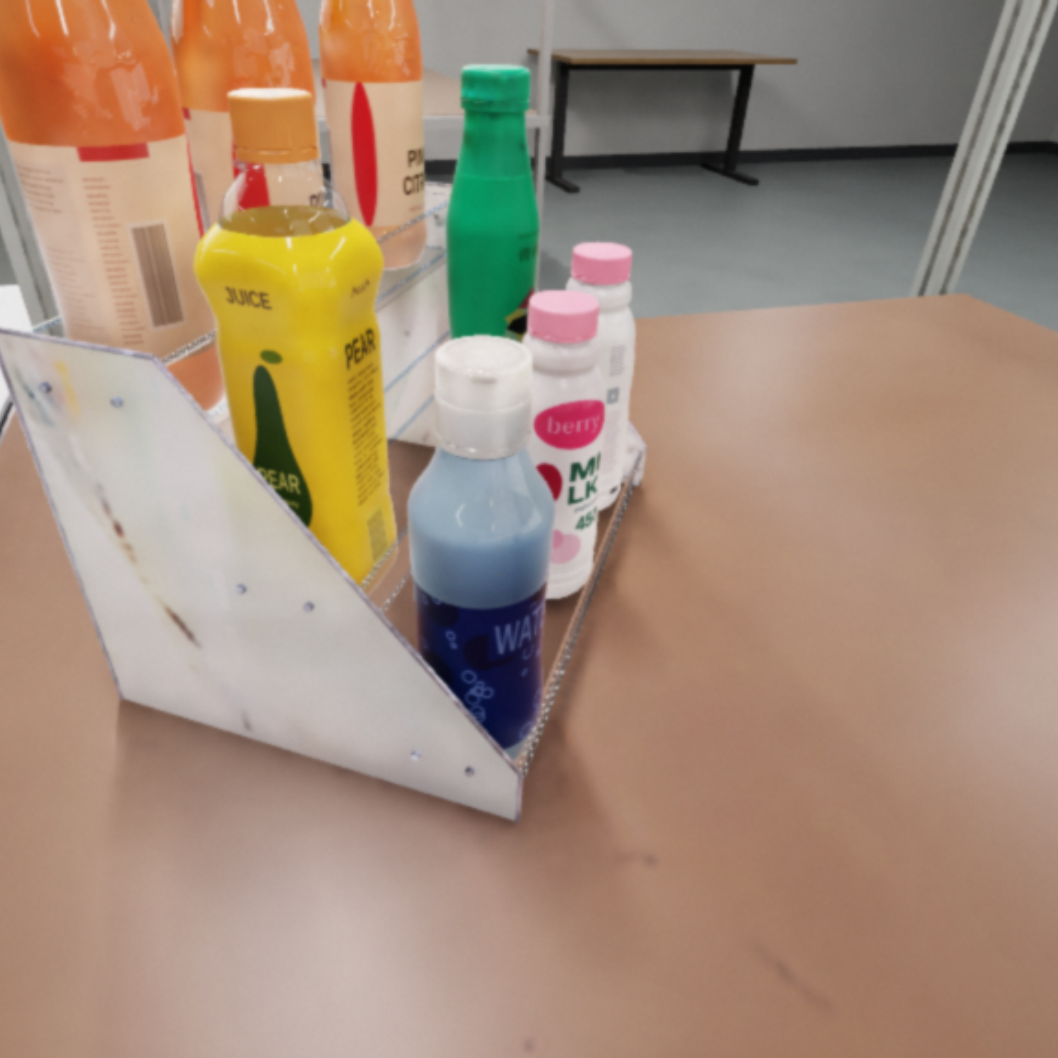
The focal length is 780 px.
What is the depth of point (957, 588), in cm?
54.9
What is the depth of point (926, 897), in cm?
36.0
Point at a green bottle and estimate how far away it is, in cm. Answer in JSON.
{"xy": [511, 232], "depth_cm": 50.9}
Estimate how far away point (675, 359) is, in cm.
87.7
